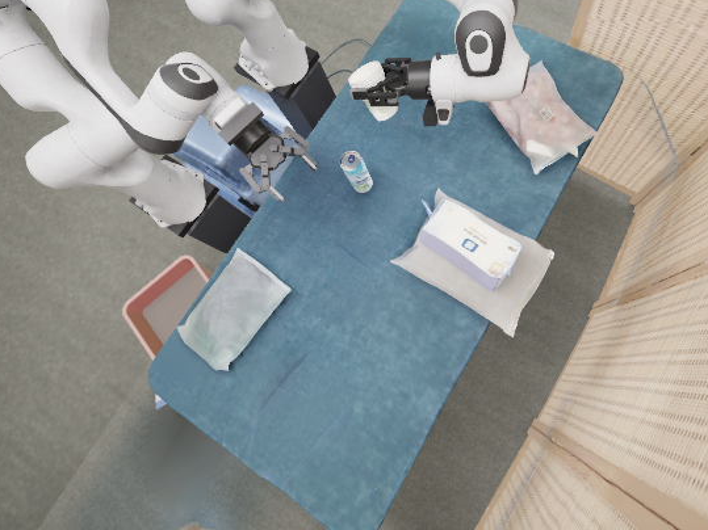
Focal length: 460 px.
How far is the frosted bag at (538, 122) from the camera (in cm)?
119.7
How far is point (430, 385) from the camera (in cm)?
109.4
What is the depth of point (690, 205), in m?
1.250
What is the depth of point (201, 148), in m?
1.322
